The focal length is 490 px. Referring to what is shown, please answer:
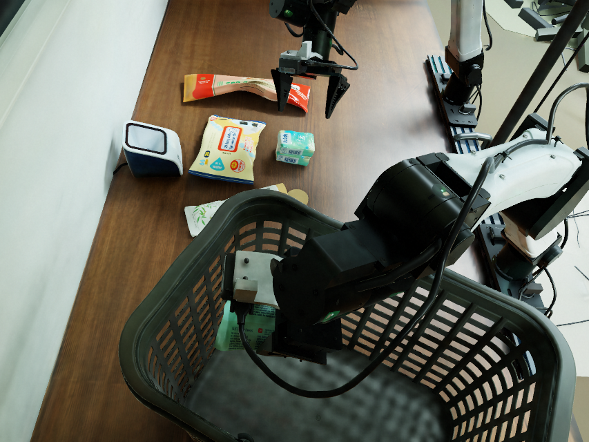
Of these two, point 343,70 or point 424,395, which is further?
point 343,70

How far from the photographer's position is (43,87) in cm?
63.0

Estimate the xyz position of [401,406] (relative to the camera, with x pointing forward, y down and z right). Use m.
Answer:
(0.726, 0.275, 0.159)

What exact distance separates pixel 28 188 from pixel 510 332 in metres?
0.78

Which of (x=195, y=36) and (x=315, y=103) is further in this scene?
(x=195, y=36)

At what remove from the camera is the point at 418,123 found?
3.909 feet

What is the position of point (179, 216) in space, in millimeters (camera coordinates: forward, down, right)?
(932, -9, -223)

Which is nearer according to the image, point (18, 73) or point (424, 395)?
point (18, 73)

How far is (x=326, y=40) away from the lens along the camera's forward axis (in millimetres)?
908

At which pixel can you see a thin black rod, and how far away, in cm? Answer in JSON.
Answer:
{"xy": [574, 56], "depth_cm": 81.4}

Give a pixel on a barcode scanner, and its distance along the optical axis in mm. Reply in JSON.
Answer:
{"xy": [166, 159], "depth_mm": 940}

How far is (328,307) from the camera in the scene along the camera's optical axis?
0.36m

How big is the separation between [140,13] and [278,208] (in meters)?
0.75

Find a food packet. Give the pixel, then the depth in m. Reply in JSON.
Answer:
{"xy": [204, 85], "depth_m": 1.139}

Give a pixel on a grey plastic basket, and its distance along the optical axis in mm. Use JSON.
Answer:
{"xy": [283, 415], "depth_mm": 698}

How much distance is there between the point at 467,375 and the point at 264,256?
19.47 inches

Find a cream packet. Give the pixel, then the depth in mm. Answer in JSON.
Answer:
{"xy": [226, 160], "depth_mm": 992}

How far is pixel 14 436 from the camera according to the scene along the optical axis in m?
0.61

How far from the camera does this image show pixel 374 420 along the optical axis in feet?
2.33

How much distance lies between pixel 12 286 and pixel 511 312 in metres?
0.59

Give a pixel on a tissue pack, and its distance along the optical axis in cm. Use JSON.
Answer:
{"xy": [289, 141], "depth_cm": 101.8}

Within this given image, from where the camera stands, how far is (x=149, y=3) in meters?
1.19

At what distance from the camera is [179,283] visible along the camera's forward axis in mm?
537
